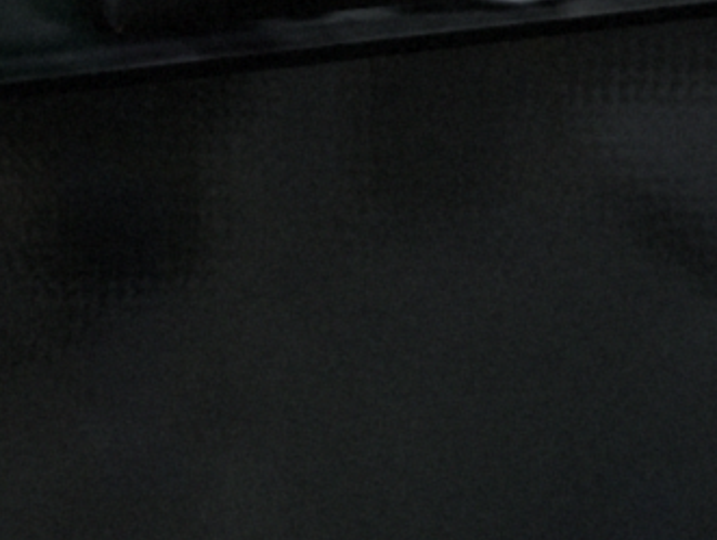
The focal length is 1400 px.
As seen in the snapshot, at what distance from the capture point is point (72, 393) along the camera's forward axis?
246 mm

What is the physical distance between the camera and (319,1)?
25.8cm

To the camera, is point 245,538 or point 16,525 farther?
point 245,538

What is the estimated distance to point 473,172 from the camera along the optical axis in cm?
25.7

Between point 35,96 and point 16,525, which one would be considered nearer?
point 35,96

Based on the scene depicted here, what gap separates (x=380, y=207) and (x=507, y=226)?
2.7 centimetres

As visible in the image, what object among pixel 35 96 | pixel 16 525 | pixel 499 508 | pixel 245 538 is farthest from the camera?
pixel 499 508

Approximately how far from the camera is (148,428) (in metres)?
0.254

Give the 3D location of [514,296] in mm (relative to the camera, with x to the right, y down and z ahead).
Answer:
(30, 5, 272)

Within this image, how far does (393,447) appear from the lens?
0.908ft

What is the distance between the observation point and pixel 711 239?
0.930ft

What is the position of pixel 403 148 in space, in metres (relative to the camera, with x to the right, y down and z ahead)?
(0.008, -0.021, 0.250)

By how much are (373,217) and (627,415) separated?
0.079 m

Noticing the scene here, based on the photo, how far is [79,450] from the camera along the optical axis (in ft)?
0.823

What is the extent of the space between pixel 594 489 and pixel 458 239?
73 millimetres

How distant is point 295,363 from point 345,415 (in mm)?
17

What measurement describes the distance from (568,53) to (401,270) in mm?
48

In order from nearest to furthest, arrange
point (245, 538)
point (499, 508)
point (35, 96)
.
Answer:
point (35, 96)
point (245, 538)
point (499, 508)

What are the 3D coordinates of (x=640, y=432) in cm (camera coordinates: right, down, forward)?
(6.0, 3.5, 29.9)

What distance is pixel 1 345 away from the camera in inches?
9.33

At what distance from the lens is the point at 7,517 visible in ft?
0.824

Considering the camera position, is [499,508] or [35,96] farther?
[499,508]
